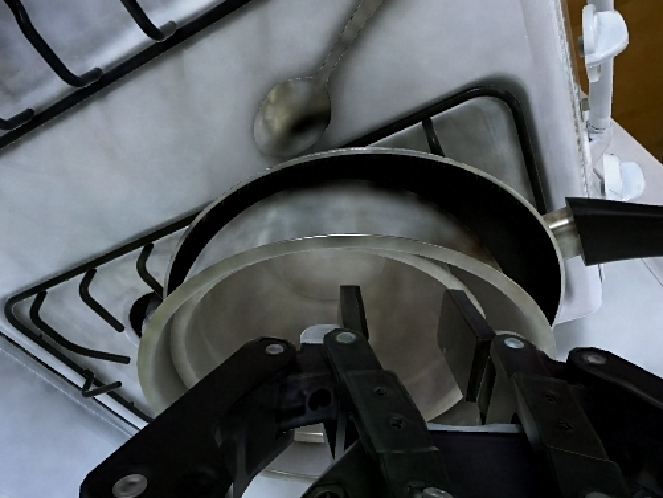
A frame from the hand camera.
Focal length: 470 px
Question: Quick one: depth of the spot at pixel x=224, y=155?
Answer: 322 mm.

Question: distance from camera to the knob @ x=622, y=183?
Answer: 394 mm.

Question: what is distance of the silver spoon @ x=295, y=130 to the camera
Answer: 290 mm.

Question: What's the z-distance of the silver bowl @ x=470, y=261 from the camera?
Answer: 190 mm.

